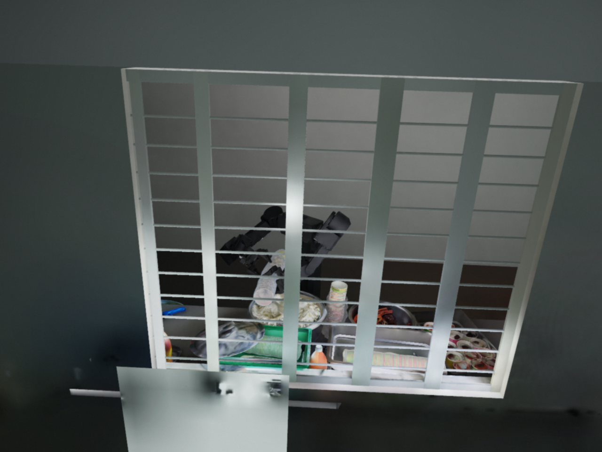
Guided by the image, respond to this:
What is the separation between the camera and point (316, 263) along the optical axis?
2133 mm

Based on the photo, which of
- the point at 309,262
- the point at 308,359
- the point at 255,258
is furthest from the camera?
the point at 255,258

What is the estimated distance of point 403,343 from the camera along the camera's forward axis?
225.2 cm

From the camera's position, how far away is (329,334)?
2185 mm

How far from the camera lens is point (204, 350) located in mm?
2035

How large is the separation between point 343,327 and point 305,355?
30.4cm

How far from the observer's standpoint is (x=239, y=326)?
2.179 metres

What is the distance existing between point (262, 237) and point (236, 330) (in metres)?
0.692

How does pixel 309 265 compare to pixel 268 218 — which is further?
pixel 268 218

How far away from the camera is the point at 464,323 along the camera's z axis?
2.582m

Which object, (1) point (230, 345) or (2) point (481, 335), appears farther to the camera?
(2) point (481, 335)

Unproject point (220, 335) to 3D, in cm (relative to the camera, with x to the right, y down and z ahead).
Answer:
(-37.8, 51.6, 210.2)

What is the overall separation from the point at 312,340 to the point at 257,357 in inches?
14.91

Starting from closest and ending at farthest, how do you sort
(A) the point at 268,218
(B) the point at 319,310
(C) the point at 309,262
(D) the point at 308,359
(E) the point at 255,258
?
(D) the point at 308,359 → (C) the point at 309,262 → (E) the point at 255,258 → (B) the point at 319,310 → (A) the point at 268,218

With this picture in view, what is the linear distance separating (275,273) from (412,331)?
750 mm

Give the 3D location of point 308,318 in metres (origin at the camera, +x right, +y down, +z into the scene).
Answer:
(0.041, 0.490, 2.351)

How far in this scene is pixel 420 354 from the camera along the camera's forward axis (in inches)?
85.73

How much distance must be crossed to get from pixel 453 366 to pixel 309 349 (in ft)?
2.409

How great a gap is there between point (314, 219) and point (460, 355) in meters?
1.065

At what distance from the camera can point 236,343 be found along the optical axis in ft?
6.683

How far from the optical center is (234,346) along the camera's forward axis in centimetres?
202.3

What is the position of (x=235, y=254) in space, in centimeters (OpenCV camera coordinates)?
(-36.6, 16.1, 248.3)

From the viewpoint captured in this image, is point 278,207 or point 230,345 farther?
point 278,207
